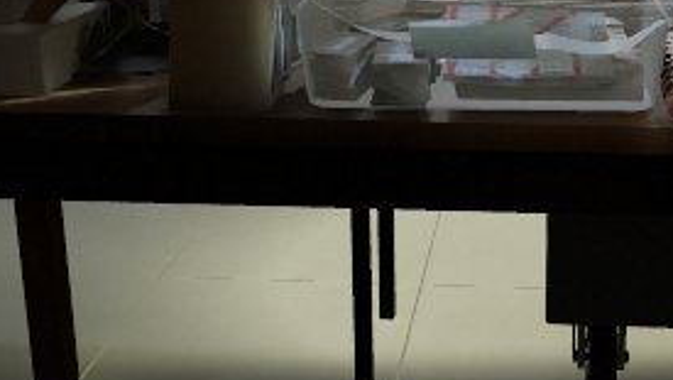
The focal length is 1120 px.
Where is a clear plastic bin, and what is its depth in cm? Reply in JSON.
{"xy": [546, 13], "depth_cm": 94.7}
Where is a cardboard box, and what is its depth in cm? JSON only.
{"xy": [206, 15], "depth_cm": 97.2}
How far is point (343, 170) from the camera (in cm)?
102.9
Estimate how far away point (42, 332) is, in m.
1.831
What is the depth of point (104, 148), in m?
1.036
